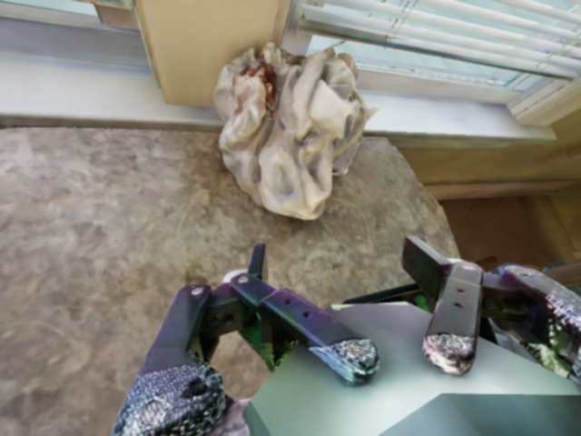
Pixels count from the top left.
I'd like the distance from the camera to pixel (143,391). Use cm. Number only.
6.1
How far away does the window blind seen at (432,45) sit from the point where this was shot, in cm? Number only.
35.4
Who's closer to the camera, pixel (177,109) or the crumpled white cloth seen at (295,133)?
crumpled white cloth seen at (295,133)
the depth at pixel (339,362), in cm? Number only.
6.4
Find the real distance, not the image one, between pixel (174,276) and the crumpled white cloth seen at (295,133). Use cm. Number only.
17.9
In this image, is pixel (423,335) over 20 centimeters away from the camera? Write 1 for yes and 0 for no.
0
